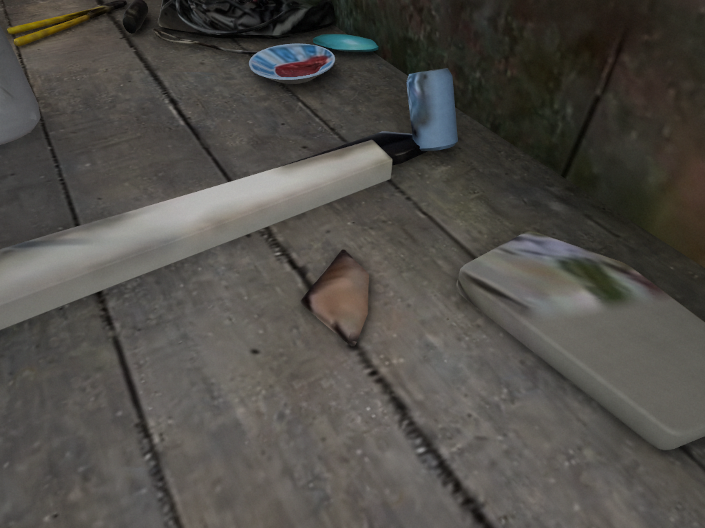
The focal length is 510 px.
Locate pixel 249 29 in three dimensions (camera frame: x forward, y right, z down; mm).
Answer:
(722, -146, -331)

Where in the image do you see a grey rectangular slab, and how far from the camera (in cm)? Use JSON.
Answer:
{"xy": [649, 350], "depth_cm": 34.2}

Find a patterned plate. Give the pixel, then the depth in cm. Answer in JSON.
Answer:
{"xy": [283, 67], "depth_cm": 68.0}

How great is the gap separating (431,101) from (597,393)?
317mm

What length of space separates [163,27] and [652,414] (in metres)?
0.793

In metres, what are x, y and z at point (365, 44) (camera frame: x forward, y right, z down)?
(0.719, 0.018, -0.310)

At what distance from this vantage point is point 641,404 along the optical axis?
1.025ft

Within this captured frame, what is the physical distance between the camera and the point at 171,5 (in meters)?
0.756

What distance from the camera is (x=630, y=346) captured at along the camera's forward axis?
1.128 ft

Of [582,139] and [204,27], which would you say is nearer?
[582,139]

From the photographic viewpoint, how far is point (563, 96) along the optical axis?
0.491m

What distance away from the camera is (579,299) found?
374mm

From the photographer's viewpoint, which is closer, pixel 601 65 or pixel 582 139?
pixel 601 65

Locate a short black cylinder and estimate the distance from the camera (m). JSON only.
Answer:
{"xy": [129, 20], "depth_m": 0.742}

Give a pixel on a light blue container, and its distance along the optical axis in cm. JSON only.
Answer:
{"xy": [439, 126], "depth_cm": 52.1}

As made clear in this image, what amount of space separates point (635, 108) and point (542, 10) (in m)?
0.130

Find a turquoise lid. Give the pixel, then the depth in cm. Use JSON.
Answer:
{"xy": [363, 47], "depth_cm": 71.7}

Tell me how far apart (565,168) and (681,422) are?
28.8cm

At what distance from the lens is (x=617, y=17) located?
1.381 ft

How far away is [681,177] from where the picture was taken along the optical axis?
1.388ft

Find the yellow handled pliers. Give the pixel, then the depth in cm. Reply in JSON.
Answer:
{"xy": [94, 14], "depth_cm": 79.8}

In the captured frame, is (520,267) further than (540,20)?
No

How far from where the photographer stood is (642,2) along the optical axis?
401 millimetres
